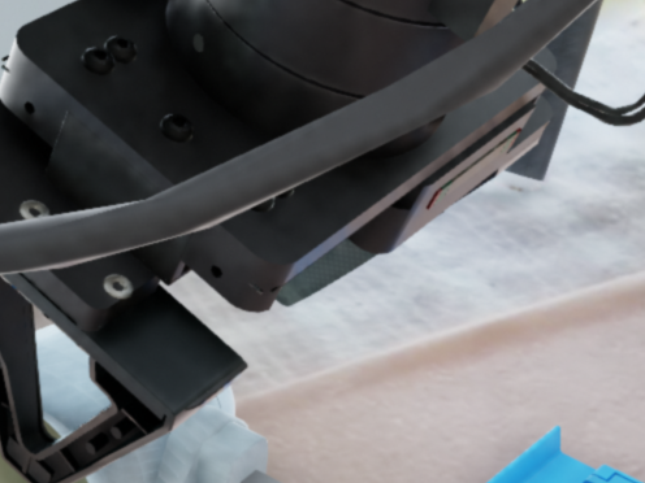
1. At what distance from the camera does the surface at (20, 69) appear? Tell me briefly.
It's about 11.5 inches away.
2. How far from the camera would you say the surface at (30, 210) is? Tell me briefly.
The camera is 11.6 inches from the surface at (30, 210).
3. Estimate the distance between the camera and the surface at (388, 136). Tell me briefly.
6.8 inches, roughly.
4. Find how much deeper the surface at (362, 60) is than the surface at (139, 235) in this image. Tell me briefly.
4.6 inches, approximately.
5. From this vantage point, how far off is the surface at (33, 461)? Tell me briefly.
Approximately 13.9 inches.
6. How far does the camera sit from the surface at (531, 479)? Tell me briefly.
Roughly 17.1 inches.
